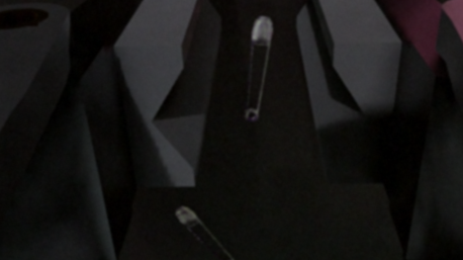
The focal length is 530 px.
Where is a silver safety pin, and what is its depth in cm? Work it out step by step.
Location: (259, 29)
Edges: (254, 120), (263, 16)
Span in the image = sqrt((263 - 254)^2 + (120 - 16)^2) = 104 px
True span ≈ 2.9 cm
Depth = focal length * true span / span in the image = 530 * 2.9 / 104 = 14.8 cm
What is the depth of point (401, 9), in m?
0.07
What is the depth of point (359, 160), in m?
0.07
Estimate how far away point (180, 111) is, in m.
0.07
